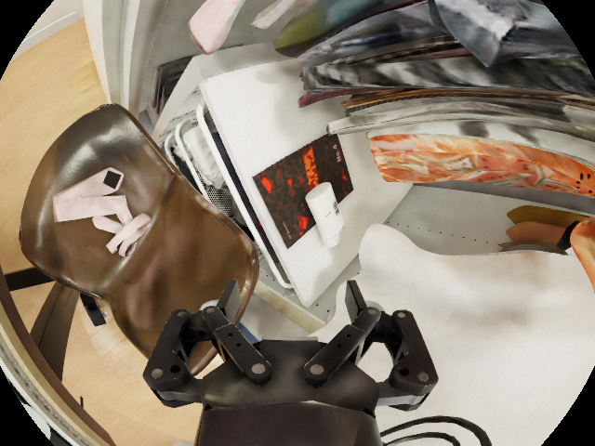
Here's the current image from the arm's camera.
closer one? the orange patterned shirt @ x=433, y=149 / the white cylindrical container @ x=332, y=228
The orange patterned shirt.
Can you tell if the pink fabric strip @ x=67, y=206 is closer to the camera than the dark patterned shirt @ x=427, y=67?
No.
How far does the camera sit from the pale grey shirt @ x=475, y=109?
6.2 in.
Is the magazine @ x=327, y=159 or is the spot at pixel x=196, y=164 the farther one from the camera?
The spot at pixel x=196, y=164.
